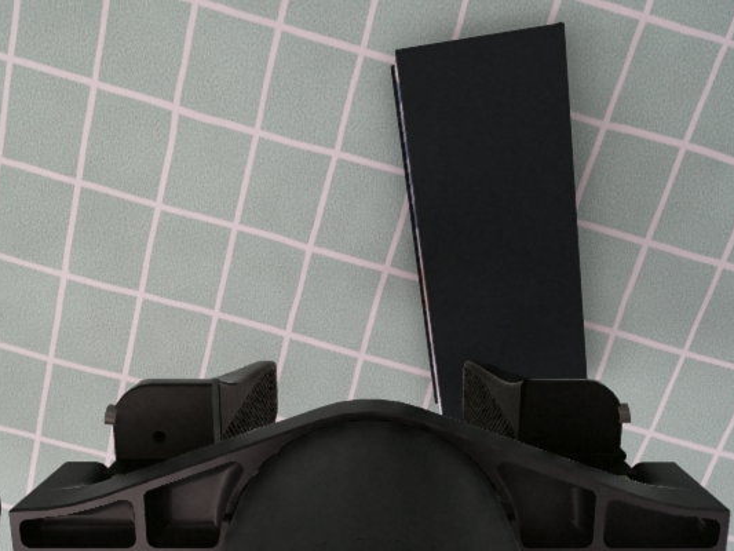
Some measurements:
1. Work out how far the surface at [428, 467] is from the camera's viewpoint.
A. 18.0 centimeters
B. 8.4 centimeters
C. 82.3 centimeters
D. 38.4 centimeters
B
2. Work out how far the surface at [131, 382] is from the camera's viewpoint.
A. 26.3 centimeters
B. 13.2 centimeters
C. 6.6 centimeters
A
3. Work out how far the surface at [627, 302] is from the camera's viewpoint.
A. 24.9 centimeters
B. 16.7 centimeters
A
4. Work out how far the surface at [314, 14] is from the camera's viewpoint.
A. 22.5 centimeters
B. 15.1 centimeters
A
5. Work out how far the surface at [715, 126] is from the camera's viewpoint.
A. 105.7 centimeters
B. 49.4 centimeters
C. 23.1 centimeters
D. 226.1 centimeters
C
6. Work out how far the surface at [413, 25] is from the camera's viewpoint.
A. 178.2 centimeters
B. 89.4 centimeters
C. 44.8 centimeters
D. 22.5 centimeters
D
